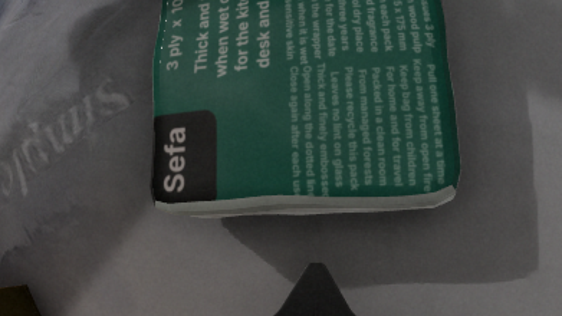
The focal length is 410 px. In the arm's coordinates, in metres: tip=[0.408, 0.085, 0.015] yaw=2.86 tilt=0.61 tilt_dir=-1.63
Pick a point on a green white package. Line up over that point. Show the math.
Green white package: at (279, 68)
Spot straight below the gripper: (331, 265)
Error right in the image: about -0.010 m
Error up in the image: about 0.063 m
Image right, in the arm's axes = (cos(yaw), sin(yaw)) = (cos(2.86), sin(2.86)) = (-0.961, 0.278)
Image up, in the arm's axes = (-sin(yaw), cos(yaw)) = (-0.278, -0.961)
Move = error right * image right + error up * image up = -0.010 * (-0.961, 0.278) + 0.063 * (-0.278, -0.961) = (-0.008, -0.063) m
Goal = tip + move = (0.408, 0.085) + (-0.008, -0.063) = (0.400, 0.022) m
Distance to move = sqrt((-0.008)^2 + (-0.063)^2) = 0.064 m
Already lined up (within 0.02 m)? 0.064 >= 0.02, so no
